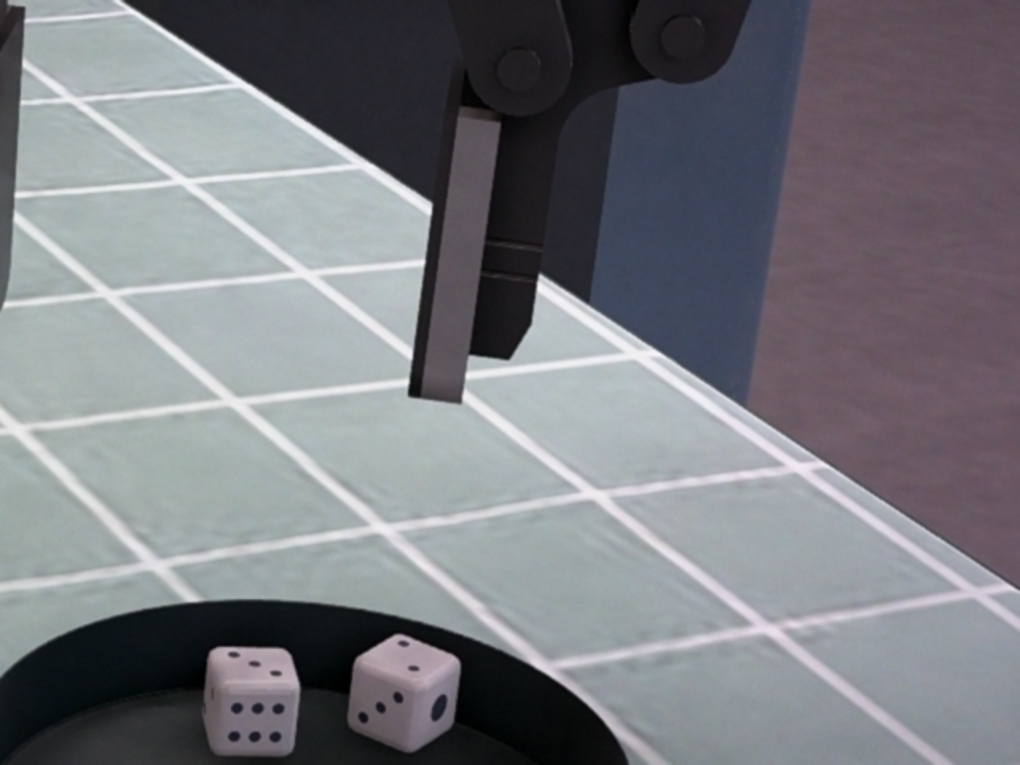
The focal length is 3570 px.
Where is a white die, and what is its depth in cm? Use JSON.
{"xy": [241, 725], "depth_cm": 46.8}
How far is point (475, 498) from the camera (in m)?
0.562
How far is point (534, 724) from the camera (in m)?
0.477
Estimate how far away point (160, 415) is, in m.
0.578
